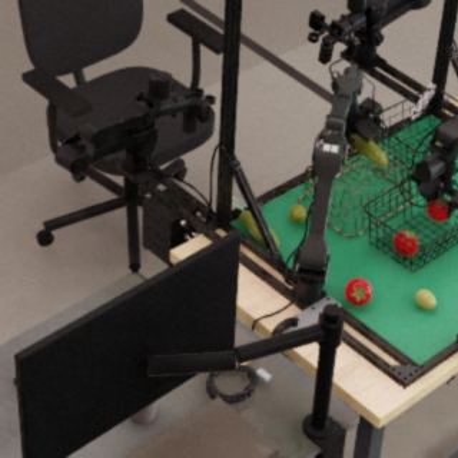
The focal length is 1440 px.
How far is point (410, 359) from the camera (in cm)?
357.6
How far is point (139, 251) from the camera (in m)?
4.80
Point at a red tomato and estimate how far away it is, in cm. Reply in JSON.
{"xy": [361, 296], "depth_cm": 369.1}
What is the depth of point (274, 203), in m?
4.02
